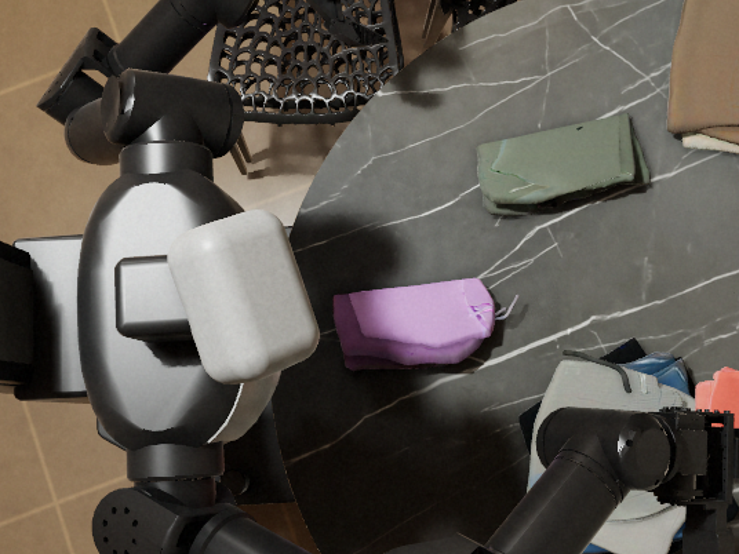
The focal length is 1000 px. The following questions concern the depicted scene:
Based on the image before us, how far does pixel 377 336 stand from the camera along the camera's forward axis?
1581mm

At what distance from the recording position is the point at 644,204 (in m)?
1.633

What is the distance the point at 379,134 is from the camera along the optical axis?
65.96 inches

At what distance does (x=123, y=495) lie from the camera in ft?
3.336

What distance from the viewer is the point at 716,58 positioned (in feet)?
5.272

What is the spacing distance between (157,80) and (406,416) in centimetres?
73.0

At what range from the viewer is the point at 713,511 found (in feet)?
3.469

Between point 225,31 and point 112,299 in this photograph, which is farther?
point 225,31

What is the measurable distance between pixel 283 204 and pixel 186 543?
1523mm

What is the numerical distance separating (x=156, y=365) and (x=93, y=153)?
1.206ft

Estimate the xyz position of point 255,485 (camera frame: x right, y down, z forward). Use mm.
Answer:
(-235, 431, 2066)

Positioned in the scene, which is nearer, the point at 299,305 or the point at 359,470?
the point at 299,305

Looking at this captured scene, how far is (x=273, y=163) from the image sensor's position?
247.0cm

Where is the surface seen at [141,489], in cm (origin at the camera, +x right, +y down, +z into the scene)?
(-23.3, 21.8, 102.2)

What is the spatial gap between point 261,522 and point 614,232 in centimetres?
116.8

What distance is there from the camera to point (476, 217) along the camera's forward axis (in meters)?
1.646

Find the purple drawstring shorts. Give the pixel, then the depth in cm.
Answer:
(418, 317), 158.5 cm

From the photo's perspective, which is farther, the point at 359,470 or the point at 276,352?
the point at 359,470
